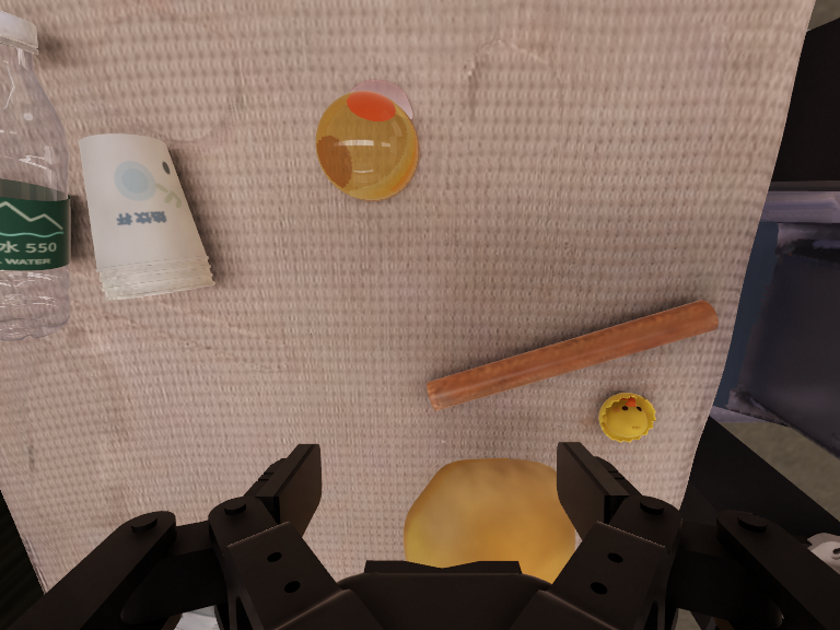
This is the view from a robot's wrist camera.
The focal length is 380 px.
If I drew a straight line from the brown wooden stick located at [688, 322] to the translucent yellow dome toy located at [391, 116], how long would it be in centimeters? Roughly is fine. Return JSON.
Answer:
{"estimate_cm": 27}
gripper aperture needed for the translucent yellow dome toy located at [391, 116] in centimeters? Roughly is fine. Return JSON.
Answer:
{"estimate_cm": 7}
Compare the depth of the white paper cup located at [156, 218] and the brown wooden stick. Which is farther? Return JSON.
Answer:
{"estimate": "brown wooden stick"}
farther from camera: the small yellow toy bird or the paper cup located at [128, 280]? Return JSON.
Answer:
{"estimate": "small yellow toy bird"}
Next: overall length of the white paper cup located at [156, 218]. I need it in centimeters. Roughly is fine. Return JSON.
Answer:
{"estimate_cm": 9}
